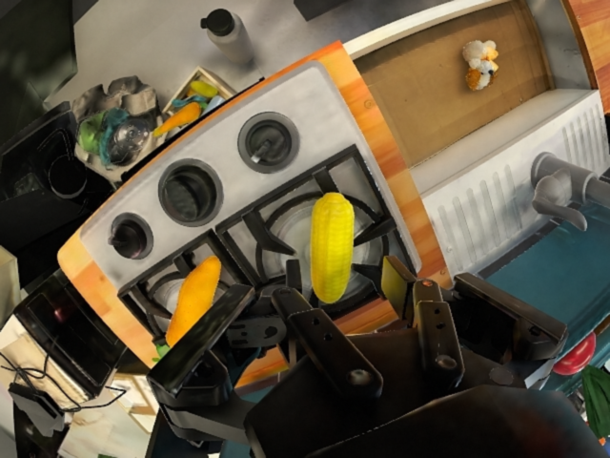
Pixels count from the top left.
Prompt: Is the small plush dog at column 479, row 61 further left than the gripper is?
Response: no

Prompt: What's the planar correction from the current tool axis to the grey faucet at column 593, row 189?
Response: right: 246 mm / up: 57 mm

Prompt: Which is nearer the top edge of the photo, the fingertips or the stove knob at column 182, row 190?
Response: the stove knob at column 182, row 190

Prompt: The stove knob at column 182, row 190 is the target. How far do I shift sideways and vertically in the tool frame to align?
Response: left: 113 mm / up: 41 mm

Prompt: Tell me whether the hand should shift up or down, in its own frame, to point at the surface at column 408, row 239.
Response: down

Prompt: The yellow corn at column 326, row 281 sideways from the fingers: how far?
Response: left: 3 mm

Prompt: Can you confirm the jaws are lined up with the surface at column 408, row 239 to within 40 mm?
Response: no

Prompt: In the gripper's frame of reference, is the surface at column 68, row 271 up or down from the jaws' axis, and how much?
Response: down: 55 mm

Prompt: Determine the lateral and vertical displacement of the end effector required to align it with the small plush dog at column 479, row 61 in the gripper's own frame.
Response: right: 195 mm / up: 189 mm

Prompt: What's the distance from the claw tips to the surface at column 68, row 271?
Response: about 328 mm

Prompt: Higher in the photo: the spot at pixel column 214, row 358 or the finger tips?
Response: the finger tips

